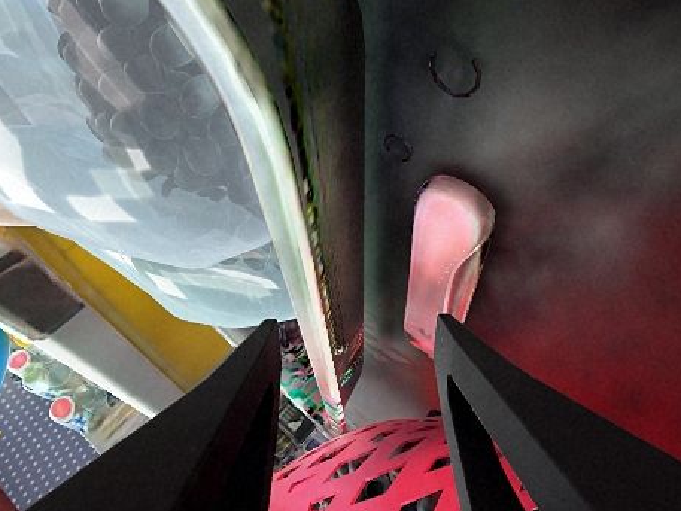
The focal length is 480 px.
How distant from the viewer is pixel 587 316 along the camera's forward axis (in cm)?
13.1

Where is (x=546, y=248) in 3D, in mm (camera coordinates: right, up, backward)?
(54, 2, -123)

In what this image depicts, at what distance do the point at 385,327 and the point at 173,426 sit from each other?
17.7 centimetres

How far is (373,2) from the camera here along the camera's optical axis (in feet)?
0.35

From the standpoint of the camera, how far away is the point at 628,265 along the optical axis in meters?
0.11

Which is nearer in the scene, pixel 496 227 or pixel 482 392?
pixel 482 392

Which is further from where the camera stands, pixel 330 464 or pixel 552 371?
pixel 330 464

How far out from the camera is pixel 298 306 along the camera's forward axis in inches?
5.13

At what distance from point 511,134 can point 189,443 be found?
0.09 m

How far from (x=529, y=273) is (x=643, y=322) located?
30 millimetres

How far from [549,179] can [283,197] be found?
62mm

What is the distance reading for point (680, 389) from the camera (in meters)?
0.13

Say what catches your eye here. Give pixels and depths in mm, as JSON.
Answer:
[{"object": "rectangular container", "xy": [288, 20], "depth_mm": 86}]

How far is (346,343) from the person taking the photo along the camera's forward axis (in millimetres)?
218

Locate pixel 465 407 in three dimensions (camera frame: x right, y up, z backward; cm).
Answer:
(2.8, -3.3, -10.4)

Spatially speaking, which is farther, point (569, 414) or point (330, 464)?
point (330, 464)

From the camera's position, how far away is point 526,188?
11.4 centimetres

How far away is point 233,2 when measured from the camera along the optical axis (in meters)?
0.08
